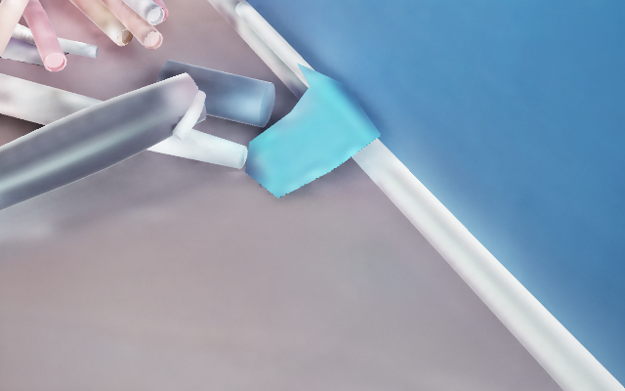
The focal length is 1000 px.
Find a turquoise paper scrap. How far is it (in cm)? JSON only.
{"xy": [287, 156], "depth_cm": 26.7}
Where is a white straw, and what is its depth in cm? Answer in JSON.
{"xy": [272, 38], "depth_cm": 29.8}
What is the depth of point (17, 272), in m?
0.240
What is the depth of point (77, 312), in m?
0.231
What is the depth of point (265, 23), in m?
0.303
